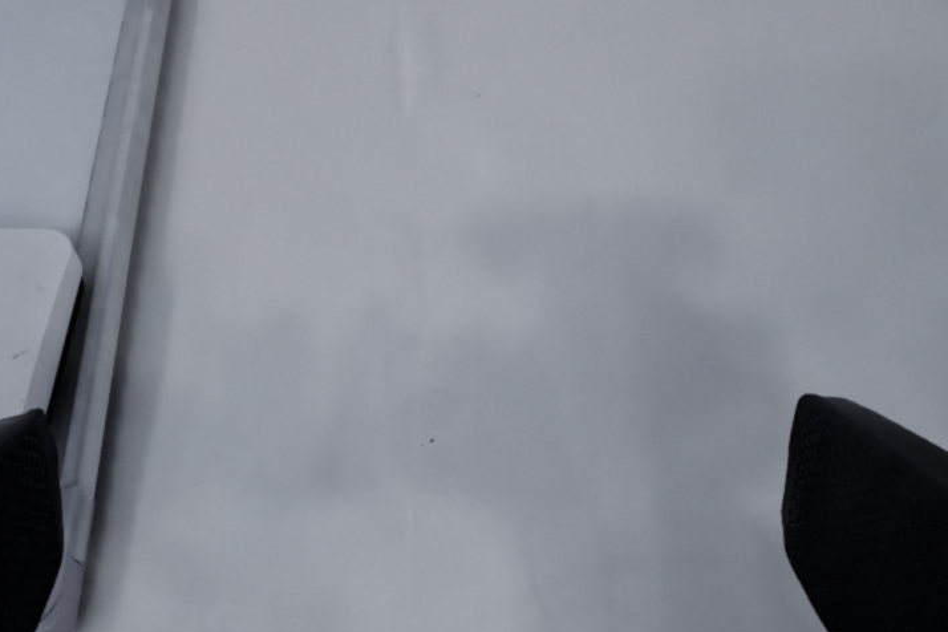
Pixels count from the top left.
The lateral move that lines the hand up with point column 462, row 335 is 1.8 cm to the right.
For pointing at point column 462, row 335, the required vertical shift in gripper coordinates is down.
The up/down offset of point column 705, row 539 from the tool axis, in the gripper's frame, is 12.7 cm down.
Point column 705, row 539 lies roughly 21.1 cm from the fingertips.
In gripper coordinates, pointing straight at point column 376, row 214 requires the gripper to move down.
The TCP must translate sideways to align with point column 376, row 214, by 1.7 cm to the left.
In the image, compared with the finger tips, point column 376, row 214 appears higher.
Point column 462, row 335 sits 34.1 cm from the camera.
